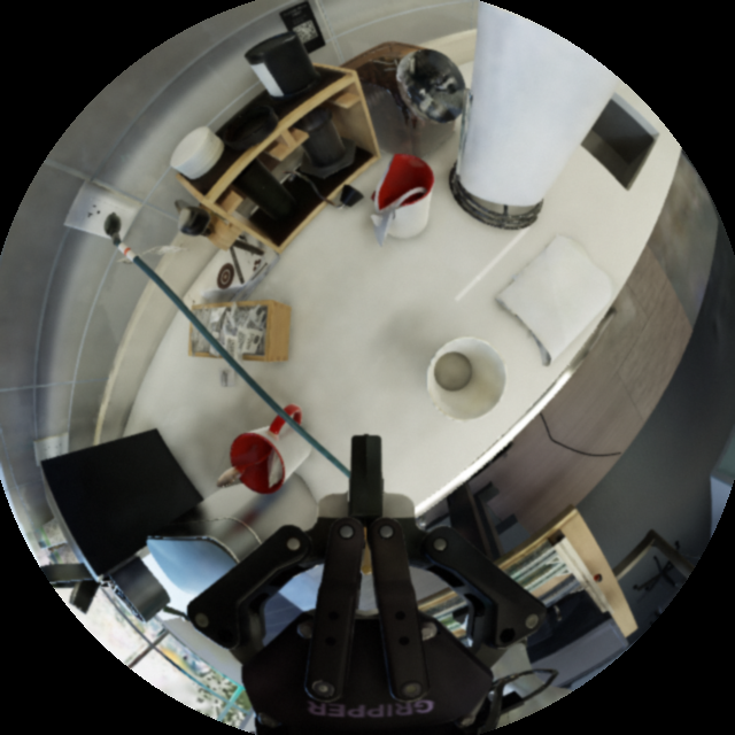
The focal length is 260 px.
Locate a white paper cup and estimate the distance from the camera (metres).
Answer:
(462, 362), 0.363 metres

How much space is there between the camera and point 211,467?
1.533 ft

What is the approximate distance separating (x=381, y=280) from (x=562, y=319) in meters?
0.288

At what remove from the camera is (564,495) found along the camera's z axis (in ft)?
3.610

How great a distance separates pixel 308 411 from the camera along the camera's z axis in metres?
0.417

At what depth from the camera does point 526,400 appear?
13.88 inches

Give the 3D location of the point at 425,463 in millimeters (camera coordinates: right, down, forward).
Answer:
(90, 149, 386)

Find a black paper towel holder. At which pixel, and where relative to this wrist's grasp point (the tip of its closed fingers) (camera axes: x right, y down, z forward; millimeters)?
[504, 216], offset (205, -262, 194)

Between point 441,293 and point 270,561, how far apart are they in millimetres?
376

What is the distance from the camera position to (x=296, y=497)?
38.0 centimetres

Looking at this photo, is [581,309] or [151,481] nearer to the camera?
[581,309]

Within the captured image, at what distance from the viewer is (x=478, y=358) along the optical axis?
319 mm

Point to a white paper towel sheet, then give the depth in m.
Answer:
(563, 302), 0.325 m

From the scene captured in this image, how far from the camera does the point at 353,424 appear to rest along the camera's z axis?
40.4 centimetres

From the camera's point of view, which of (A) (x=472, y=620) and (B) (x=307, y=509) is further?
(B) (x=307, y=509)

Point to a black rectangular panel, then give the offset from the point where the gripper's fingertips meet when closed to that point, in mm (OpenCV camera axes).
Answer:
(122, 500), offset (-470, 218, 184)

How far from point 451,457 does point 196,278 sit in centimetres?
58.4

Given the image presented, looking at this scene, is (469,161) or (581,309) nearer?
(469,161)

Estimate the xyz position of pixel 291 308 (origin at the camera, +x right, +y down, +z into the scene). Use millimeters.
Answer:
(-124, -96, 412)

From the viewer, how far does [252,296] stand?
427mm

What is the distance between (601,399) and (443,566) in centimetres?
159.5
